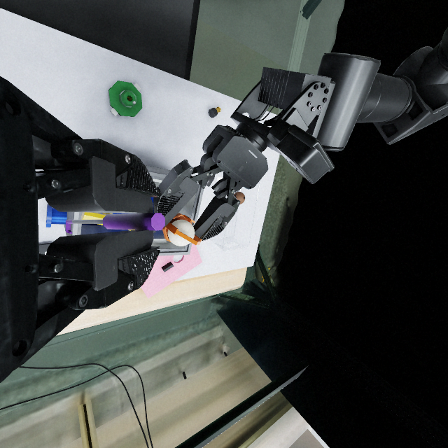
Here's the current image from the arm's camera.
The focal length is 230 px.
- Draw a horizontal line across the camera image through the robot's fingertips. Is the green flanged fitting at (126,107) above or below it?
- above
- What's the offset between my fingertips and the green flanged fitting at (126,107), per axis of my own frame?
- left 15.7 cm; up 21.1 cm; forward 22.7 cm
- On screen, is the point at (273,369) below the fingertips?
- yes
